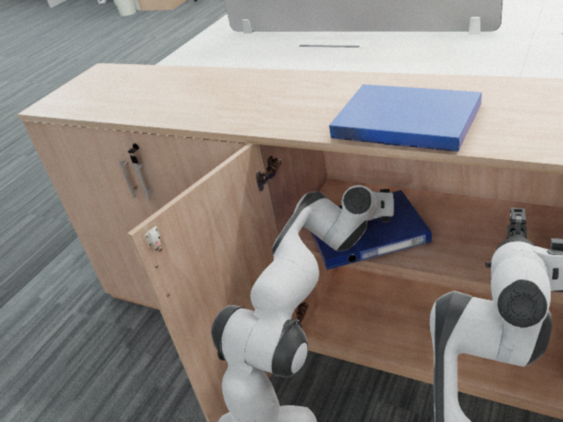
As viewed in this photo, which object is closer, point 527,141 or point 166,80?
point 527,141

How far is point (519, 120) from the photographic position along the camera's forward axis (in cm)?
132.4

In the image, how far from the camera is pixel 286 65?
7.192ft

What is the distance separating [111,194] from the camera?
1.923m

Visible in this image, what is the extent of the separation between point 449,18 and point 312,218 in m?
1.181

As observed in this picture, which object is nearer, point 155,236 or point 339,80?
point 155,236

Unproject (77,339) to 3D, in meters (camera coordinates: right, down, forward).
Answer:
(-0.812, 0.514, 2.238)

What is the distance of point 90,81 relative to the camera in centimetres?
200.9

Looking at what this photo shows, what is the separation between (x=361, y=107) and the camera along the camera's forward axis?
1427 millimetres

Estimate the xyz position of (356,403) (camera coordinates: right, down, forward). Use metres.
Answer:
(0.242, 0.620, 1.803)

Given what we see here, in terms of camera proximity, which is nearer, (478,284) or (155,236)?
(155,236)

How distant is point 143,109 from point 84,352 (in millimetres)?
1027

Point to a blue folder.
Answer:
(448, 114)

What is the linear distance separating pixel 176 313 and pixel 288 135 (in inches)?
21.26

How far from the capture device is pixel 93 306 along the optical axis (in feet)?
7.812

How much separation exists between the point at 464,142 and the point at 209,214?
0.641 meters

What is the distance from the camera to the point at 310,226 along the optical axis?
1447 millimetres

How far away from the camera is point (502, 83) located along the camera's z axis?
4.881 ft
